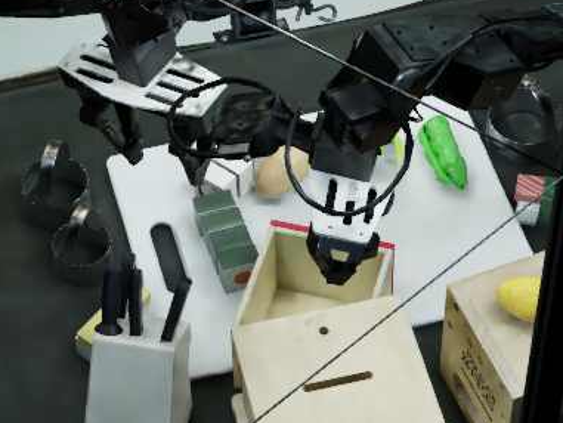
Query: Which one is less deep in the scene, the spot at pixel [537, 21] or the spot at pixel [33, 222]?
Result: The spot at pixel [537, 21] is closer.
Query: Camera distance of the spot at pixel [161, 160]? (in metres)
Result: Roughly 2.01 m.
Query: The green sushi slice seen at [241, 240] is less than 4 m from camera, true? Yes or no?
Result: yes
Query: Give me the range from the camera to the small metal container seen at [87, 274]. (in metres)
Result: The camera is 1.91 m from the small metal container seen at [87, 274].
